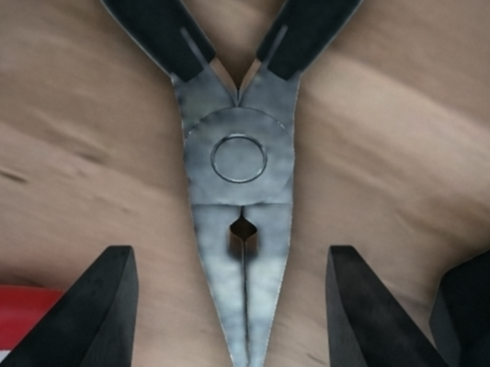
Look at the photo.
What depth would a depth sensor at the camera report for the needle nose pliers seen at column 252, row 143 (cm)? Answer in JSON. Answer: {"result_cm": 11.5}
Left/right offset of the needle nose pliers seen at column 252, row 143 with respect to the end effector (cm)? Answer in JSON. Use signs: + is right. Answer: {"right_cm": 0.3}
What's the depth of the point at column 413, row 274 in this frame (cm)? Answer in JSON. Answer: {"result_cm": 14.6}
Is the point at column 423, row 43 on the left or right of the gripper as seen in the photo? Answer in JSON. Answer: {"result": "right"}
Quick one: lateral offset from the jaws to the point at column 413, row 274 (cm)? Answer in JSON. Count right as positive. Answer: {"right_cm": 4.0}
